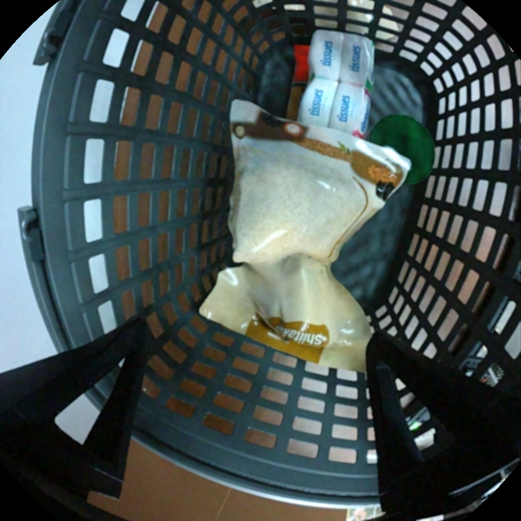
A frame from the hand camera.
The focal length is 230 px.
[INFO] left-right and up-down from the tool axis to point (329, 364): 5.9 cm to the right / 8.7 cm down
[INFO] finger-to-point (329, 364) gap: 11.9 cm
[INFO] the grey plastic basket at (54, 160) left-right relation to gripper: left
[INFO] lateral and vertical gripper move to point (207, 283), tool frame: 10.1 cm to the left / 13.1 cm down
